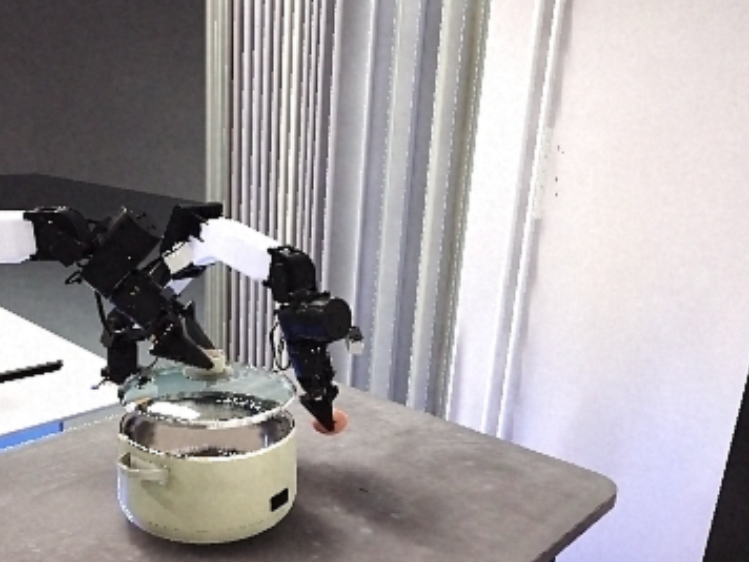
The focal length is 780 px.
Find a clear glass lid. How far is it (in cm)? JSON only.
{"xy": [177, 403], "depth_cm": 96.4}
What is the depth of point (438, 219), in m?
2.23
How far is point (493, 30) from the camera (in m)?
1.94
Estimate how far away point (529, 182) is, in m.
1.96
